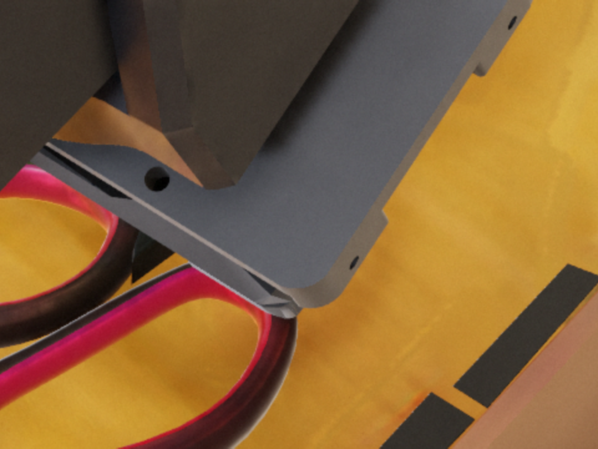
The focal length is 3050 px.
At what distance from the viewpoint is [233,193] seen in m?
0.47

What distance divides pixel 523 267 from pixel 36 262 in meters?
0.10

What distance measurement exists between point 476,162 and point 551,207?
0.061ft

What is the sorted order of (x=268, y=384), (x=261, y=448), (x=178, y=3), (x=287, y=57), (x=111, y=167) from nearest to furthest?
(x=178, y=3) < (x=287, y=57) < (x=111, y=167) < (x=268, y=384) < (x=261, y=448)

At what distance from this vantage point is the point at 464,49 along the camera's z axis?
1.527 ft

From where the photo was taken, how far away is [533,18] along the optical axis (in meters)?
0.65

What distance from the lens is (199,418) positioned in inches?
20.98

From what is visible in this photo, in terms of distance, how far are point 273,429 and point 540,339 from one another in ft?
0.19

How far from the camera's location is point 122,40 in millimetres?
400

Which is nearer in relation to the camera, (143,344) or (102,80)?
(102,80)

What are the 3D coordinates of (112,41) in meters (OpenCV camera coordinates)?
(-0.025, -0.024, 0.402)

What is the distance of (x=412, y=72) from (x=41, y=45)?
9.6 centimetres

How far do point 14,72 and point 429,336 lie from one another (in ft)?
0.79

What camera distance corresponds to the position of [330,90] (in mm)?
467

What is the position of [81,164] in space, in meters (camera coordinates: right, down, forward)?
(-0.034, -0.009, 0.474)

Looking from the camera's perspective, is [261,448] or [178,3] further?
[261,448]

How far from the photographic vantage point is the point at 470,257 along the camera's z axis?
2.037 ft

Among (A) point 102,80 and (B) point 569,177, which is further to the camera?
(B) point 569,177

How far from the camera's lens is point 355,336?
610mm

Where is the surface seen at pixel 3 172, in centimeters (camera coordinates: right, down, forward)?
(-3.8, -0.7, 39.4)

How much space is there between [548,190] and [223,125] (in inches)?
8.35

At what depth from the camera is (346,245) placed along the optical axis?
461 millimetres

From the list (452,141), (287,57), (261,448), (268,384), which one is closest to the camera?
(287,57)
